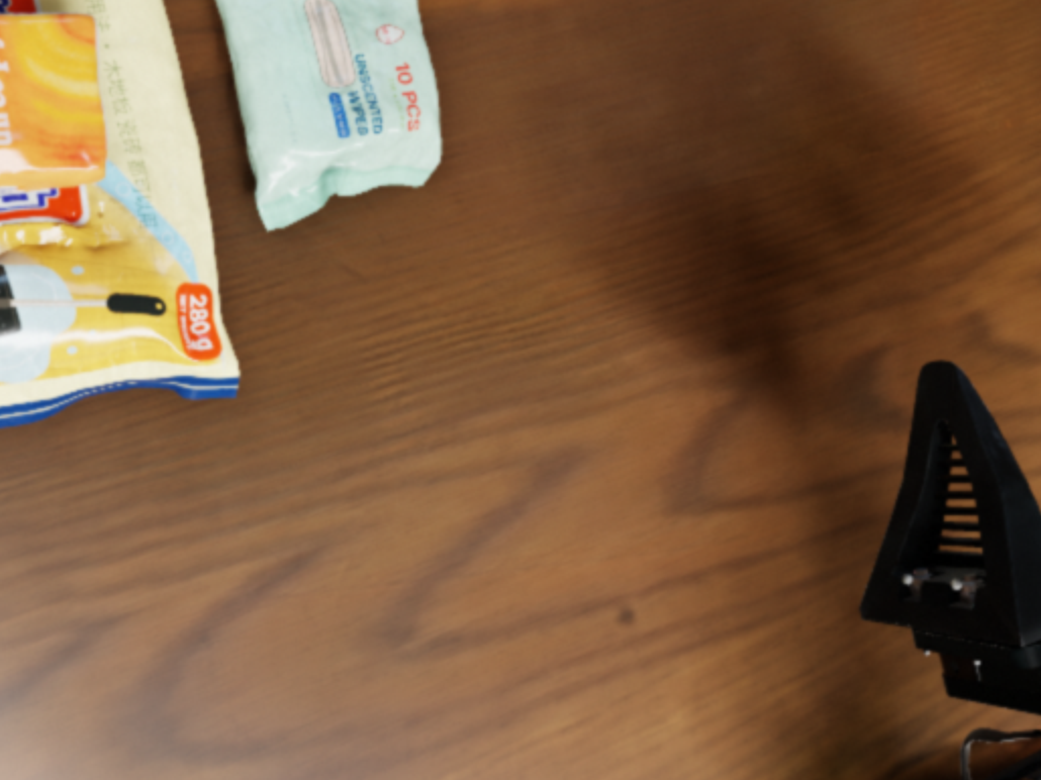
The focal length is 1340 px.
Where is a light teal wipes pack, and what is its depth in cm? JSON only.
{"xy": [334, 57], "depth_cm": 49.6}
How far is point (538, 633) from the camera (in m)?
0.538
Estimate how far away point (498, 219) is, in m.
0.542
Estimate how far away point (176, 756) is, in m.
0.484
